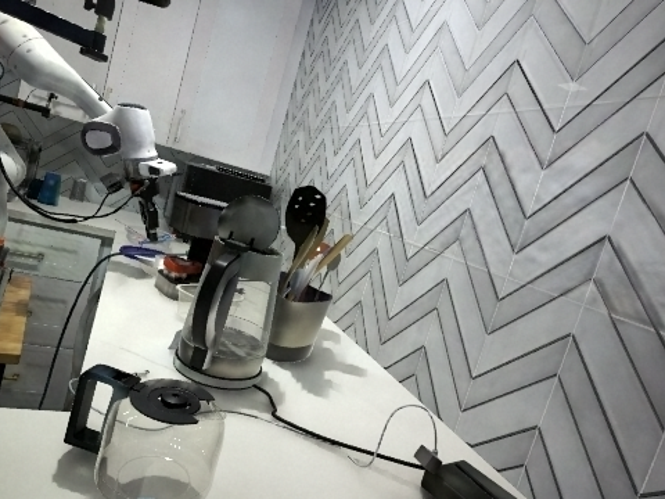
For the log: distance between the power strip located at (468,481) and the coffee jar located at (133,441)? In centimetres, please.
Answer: around 44.9cm
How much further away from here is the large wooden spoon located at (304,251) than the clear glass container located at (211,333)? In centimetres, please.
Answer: around 16.1cm
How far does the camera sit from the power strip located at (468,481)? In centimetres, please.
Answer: around 64.1cm
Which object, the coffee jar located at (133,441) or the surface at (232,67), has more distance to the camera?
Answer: the surface at (232,67)
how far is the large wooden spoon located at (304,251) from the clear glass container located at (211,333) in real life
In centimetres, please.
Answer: around 24.3cm
